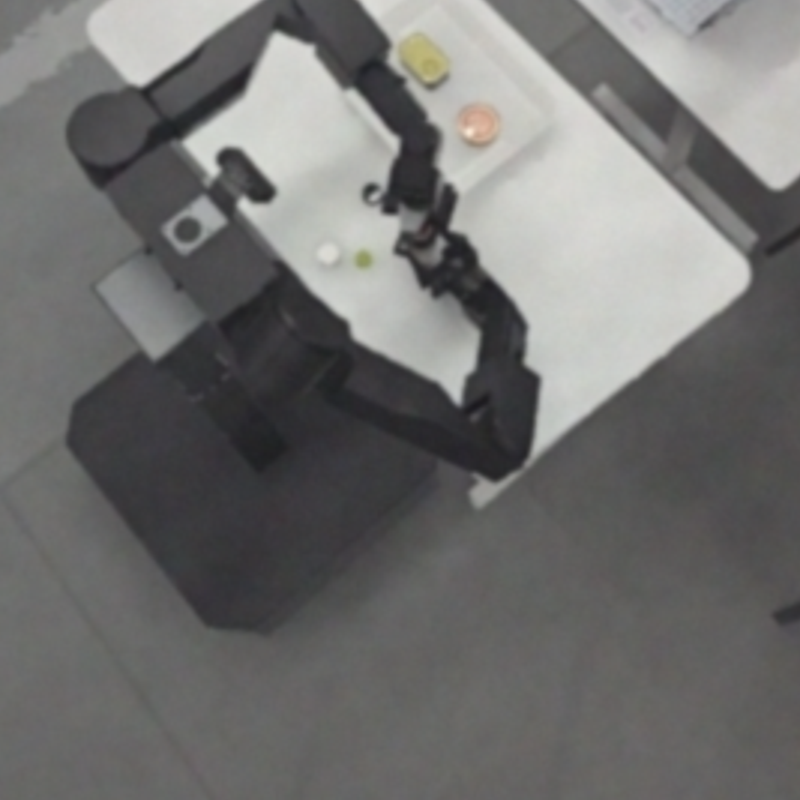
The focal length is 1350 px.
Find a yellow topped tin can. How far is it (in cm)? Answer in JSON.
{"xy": [420, 61], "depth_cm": 243.3}
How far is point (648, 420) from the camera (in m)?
3.011
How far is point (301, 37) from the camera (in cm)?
204.9
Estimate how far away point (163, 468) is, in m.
2.756
